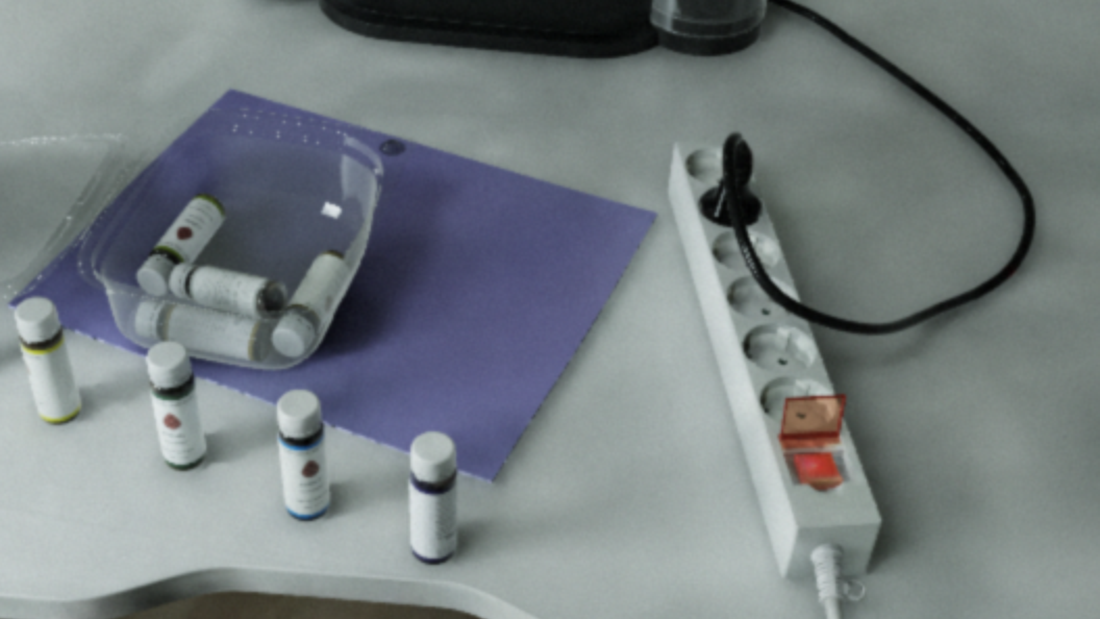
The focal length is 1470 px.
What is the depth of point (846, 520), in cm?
72.2
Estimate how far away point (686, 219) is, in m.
0.93
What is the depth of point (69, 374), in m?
0.81
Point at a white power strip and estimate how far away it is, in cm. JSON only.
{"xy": [828, 478], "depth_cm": 74.2}
